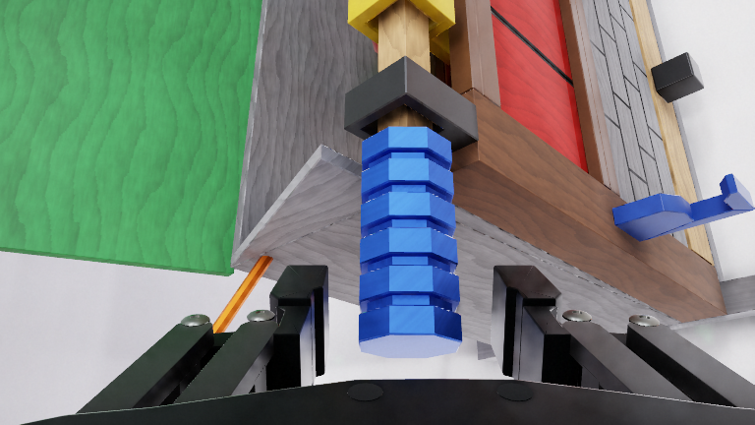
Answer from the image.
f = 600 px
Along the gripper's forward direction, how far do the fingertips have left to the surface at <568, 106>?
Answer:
About 9.0 centimetres.
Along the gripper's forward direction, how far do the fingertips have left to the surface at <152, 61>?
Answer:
About 11.4 centimetres.
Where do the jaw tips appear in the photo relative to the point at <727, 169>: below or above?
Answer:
Below.
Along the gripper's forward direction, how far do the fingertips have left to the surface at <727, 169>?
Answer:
About 15.6 centimetres.
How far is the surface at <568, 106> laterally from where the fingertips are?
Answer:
Right: 5.8 centimetres.
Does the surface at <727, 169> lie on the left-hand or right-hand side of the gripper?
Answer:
Right.
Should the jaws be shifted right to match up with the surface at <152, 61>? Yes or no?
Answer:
No.
